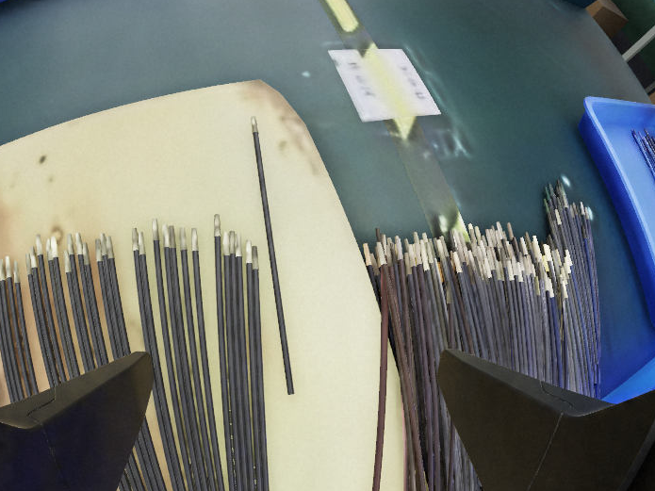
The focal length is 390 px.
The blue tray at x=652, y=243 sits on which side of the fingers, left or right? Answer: right
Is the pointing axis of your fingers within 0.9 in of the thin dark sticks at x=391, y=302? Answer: no
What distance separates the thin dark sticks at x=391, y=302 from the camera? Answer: 6.4 in
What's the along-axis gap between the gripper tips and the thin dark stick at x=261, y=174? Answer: 3.2 in
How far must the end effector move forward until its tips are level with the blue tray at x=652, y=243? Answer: 4.1 in
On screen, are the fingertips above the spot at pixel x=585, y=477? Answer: yes
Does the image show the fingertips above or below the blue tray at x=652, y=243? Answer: below
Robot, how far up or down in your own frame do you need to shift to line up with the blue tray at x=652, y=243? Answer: 1.1 in up
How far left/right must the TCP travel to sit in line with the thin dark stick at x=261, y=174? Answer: 0.5 in left
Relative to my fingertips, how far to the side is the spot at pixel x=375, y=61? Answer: 2.4 in right
